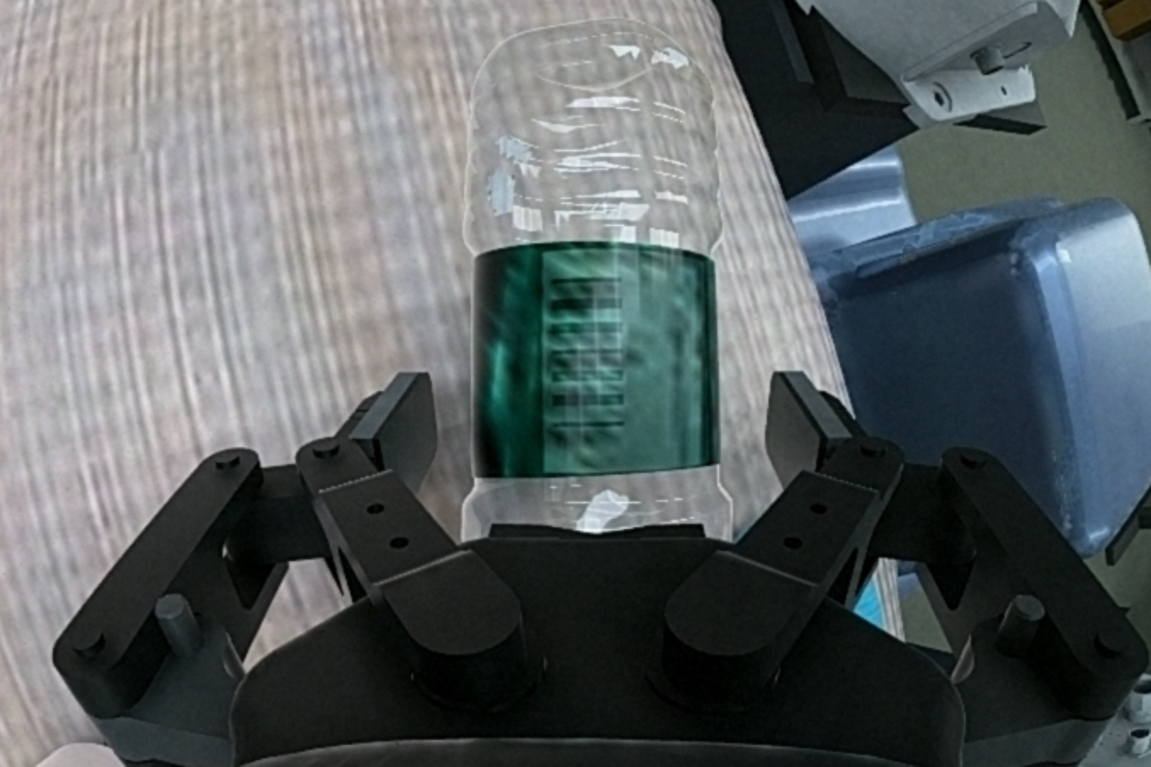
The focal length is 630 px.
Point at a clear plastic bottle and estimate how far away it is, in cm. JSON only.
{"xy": [599, 403], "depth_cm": 12.3}
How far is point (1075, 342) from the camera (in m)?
0.272
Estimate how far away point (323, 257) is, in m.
0.166
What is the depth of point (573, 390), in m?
0.123
